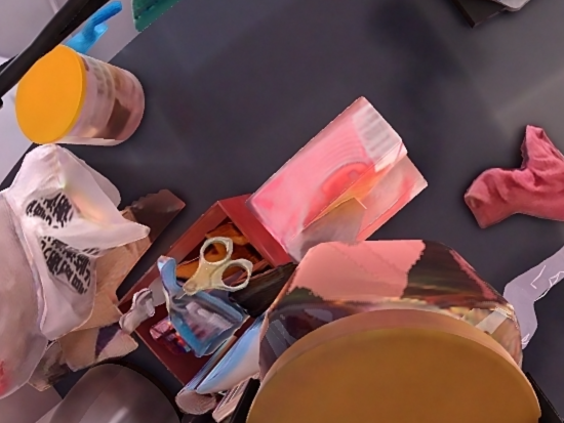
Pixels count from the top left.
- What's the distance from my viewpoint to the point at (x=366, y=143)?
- approx. 25.3 cm
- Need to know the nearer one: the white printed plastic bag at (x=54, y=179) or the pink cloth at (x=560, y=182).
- the pink cloth
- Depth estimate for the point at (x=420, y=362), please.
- approx. 8.3 cm
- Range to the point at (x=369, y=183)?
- approx. 26.7 cm
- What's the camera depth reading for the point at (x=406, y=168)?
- approx. 29.1 cm
